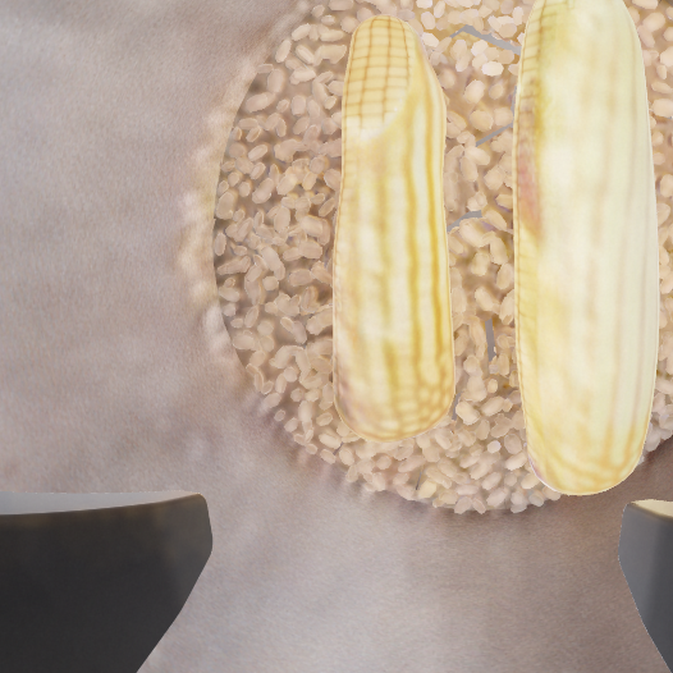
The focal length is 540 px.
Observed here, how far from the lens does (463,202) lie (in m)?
0.205

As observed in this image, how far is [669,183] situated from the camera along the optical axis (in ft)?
0.580

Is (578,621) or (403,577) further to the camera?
(403,577)

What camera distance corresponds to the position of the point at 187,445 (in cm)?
20.7

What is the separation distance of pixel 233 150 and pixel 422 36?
9.8 centimetres

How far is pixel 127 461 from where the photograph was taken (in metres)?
0.178

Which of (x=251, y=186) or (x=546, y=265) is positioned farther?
(x=251, y=186)

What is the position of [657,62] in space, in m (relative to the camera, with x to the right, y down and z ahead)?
(0.126, -0.106, 0.164)

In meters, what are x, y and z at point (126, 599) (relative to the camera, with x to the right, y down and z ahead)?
(-0.027, 0.033, 0.059)

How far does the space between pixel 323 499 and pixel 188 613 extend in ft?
0.308

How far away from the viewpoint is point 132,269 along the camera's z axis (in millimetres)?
197

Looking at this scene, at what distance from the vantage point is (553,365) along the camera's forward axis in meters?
0.173

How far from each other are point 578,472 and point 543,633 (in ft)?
0.214

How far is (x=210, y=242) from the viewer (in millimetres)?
248

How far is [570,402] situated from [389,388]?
0.063m

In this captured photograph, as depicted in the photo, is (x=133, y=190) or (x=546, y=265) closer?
(x=546, y=265)

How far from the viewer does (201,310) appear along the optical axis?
0.242 metres
